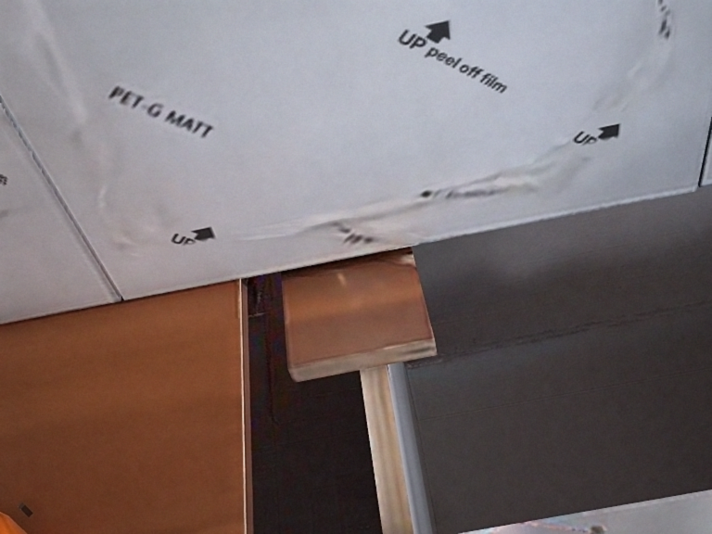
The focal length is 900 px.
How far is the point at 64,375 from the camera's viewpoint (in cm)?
54.6

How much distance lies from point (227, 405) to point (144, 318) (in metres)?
0.092

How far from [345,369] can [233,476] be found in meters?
0.102

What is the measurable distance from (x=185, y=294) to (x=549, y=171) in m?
0.239

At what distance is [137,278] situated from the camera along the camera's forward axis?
0.563 m

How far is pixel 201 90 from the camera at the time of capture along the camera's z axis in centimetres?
45.6

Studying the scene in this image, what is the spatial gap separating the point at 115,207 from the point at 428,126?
18.4 centimetres

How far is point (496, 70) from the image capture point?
1.532 feet

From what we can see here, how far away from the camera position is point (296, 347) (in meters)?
0.550

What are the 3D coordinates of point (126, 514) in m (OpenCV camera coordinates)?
(-0.123, 0.132, 0.479)

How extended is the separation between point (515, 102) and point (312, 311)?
0.595ft

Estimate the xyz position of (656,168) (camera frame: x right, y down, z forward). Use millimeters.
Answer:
(180, -59, 537)

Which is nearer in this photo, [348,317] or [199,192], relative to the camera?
[199,192]

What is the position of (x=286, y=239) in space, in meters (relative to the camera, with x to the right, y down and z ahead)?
(-0.043, -0.017, 0.550)

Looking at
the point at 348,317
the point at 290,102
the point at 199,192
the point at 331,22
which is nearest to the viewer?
the point at 331,22

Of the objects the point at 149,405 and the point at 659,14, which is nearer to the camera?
the point at 659,14

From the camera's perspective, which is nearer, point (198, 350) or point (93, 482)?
point (93, 482)

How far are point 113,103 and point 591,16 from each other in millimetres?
245

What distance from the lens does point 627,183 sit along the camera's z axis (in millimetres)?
544

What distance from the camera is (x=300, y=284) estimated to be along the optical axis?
0.580m

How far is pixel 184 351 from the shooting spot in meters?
0.544

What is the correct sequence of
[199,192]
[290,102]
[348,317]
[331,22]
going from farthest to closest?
[348,317] > [199,192] > [290,102] > [331,22]

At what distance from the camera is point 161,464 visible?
49.6 centimetres
